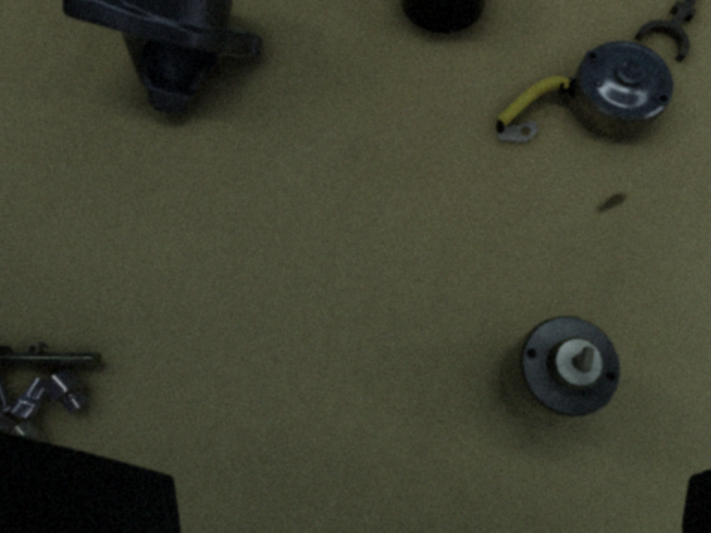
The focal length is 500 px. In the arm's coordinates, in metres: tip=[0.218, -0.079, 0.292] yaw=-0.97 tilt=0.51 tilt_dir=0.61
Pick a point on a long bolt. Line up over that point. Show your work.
Long bolt: pixel (0, 356)
Where the gripper would land: (422, 427)
Gap right in the image ≈ -0.268 m
Gap up in the image ≈ 0.043 m
Image right, in the arm's axes = (cos(yaw), sin(yaw)) = (cos(-0.97), sin(-0.97)) = (0.565, -0.825)
Image up, in the arm's axes = (-sin(yaw), cos(yaw)) = (0.825, 0.565)
Move = gap right * image right + gap up * image up = -0.268 * (0.565, -0.825) + 0.043 * (0.825, 0.565) = (-0.116, 0.245) m
New position = tip + move = (0.218, -0.079) + (-0.116, 0.245) = (0.102, 0.166) m
Length of the move = sqrt((-0.116)^2 + 0.245^2) = 0.271 m
Lined up to begin with (within 0.02 m)? 0.271 >= 0.02, so no
